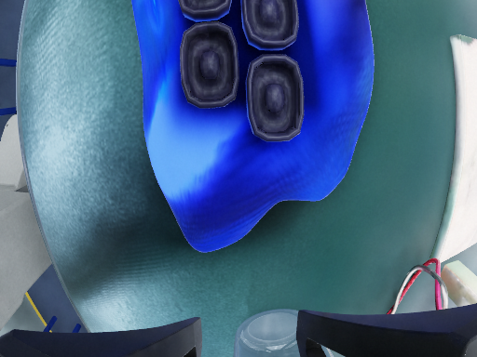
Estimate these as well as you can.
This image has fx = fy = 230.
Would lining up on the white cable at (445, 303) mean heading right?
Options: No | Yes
Yes
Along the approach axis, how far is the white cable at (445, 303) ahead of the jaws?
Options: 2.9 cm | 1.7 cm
2.9 cm
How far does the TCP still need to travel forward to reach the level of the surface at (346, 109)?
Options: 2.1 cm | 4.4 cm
4.4 cm
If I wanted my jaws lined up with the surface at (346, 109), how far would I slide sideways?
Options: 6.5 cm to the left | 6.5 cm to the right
6.5 cm to the right
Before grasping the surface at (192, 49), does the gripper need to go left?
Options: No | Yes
Yes
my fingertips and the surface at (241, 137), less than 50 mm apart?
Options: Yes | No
No
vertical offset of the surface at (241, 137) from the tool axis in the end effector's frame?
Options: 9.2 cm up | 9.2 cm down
9.2 cm up
